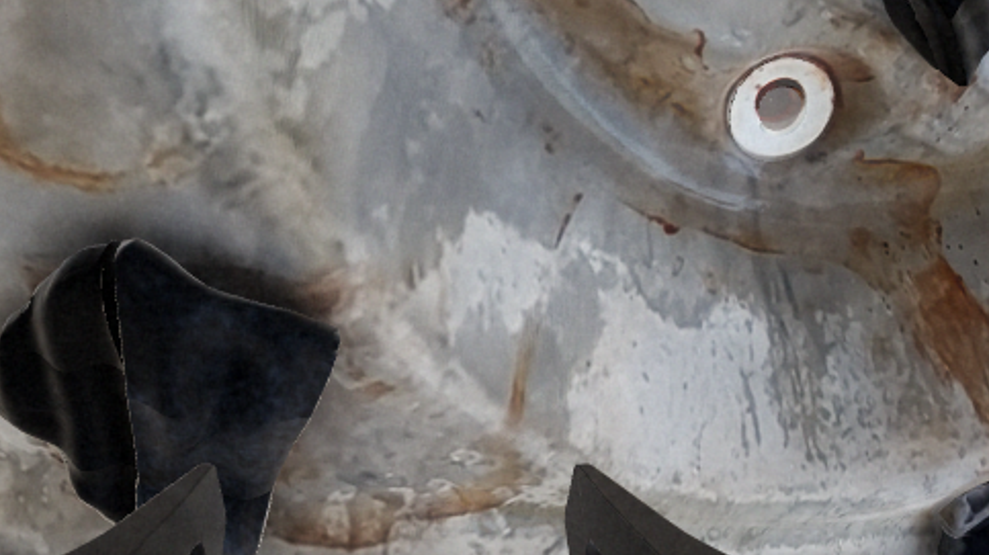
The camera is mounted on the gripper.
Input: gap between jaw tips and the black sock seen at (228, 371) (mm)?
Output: 72
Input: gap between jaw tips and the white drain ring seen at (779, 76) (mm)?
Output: 297
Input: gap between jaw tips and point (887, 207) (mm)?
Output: 363
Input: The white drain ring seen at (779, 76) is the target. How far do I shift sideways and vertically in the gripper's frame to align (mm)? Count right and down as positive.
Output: 194, -62
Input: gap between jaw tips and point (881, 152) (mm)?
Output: 341
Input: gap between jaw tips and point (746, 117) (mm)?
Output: 290
